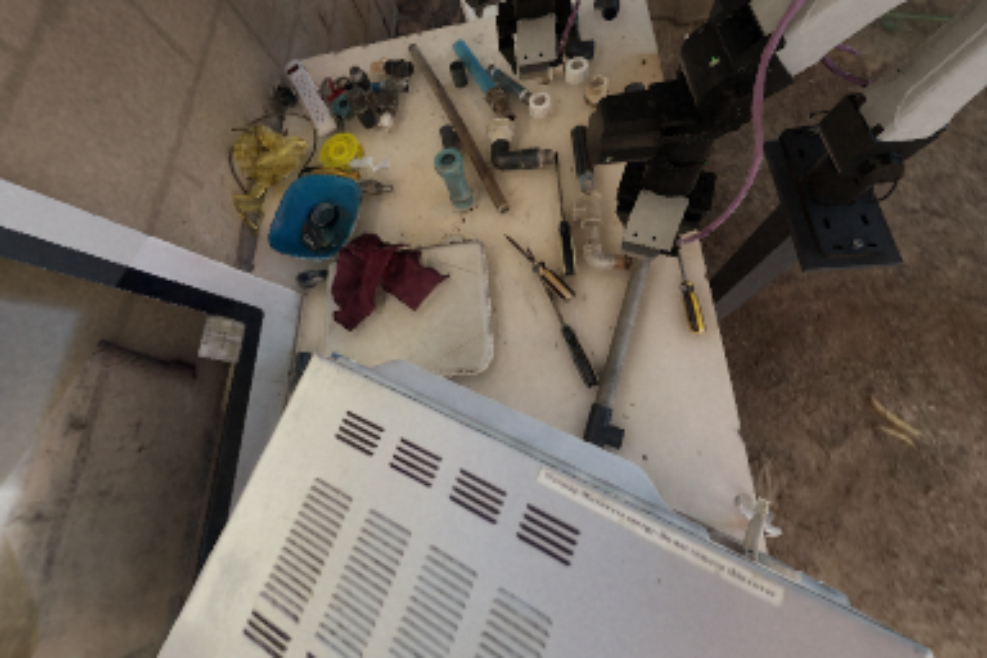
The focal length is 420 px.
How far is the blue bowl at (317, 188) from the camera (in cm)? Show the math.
Actual size ≈ 16.4 cm
Edges: (305, 259), (326, 174)
Apparent size = √((326 − 305)² + (259 − 174)²) = 88 px
Distance = focal length × actual size / apparent size = 420 × 16.4 / 88 = 78.3 cm
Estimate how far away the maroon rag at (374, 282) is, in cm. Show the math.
Actual size ≈ 16.0 cm
Edges: (337, 323), (406, 249)
Apparent size = √((406 − 337)² + (323 − 249)²) = 101 px
Distance = focal length × actual size / apparent size = 420 × 16.0 / 101 = 66.5 cm
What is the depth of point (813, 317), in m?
1.167
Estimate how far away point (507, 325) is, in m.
0.645
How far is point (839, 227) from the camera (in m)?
0.540
